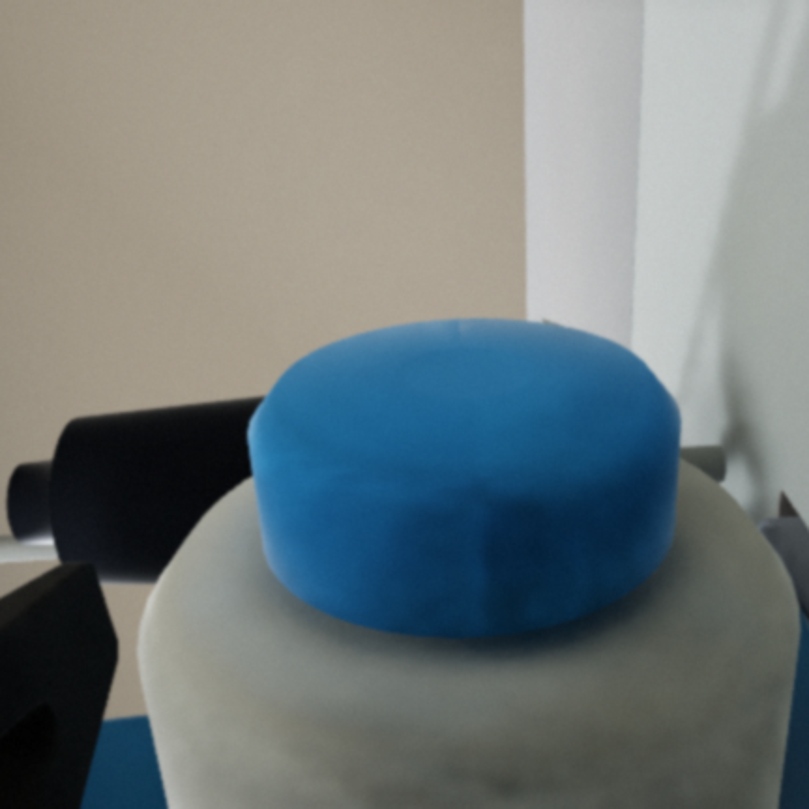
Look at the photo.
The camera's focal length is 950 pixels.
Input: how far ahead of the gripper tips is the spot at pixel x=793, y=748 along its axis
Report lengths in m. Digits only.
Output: 0.031
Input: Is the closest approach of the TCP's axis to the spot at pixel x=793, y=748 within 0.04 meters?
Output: no
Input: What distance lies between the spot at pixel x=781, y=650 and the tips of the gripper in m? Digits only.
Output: 0.048
